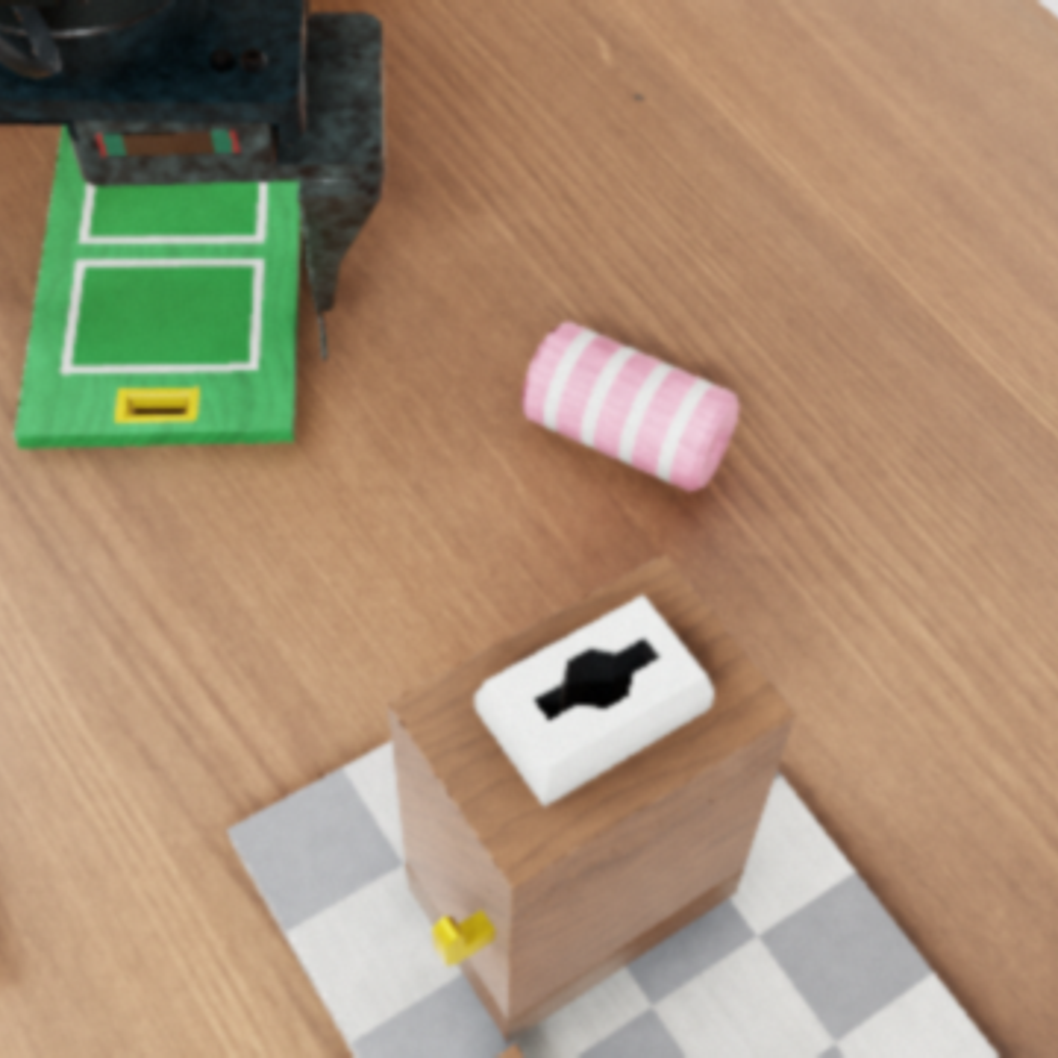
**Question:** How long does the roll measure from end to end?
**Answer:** 60 mm.

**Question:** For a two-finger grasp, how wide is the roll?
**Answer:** 31 mm.

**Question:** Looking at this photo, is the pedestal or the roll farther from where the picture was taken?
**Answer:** The roll.

